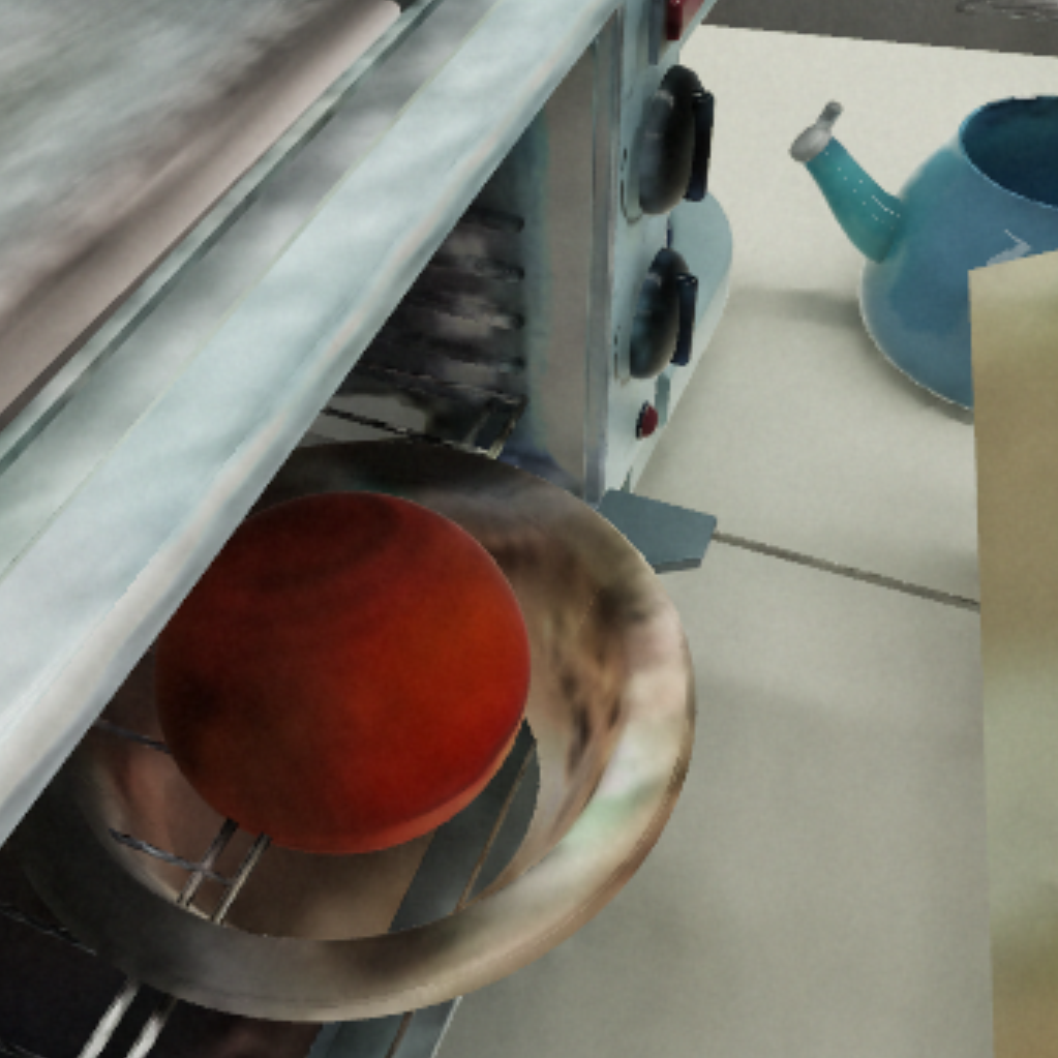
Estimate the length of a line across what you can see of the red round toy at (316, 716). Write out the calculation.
Real size ≈ 7.6 cm
Endpoints: (239, 822), (459, 524)
Size in the image = √((459 - 239)² + (822 - 524)²) = 370 px
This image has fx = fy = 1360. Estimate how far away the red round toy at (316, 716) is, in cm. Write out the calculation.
Depth = focal length × real size / size in the image = 1360 × 7.6 / 370 = 27.9 cm
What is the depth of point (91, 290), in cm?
21.1
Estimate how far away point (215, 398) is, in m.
0.185
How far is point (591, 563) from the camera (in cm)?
31.2
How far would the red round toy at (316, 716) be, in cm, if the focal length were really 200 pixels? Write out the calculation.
Depth = focal length × real size / size in the image = 200 × 7.6 / 370 = 4.1 cm
